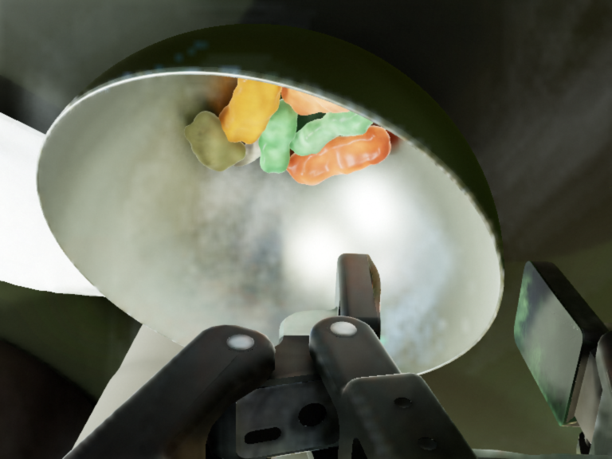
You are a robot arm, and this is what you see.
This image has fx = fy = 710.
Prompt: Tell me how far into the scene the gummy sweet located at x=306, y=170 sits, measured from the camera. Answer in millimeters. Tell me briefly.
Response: In this image, the depth of the gummy sweet located at x=306, y=170 is roughly 223 mm.

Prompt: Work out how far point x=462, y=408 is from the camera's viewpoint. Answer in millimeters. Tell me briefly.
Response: The z-distance from the camera to point x=462, y=408 is 335 mm.

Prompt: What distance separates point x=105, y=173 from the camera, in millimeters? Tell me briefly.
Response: Along the camera's viewing axis, point x=105, y=173 is 208 mm out.

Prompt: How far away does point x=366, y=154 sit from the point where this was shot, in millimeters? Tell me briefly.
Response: The estimated depth of point x=366, y=154 from the camera is 211 mm.

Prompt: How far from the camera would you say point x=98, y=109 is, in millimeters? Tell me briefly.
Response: From the lens, point x=98, y=109 is about 187 mm away.

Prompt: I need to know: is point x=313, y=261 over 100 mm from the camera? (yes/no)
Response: Yes.

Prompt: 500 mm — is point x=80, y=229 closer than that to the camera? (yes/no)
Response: Yes.

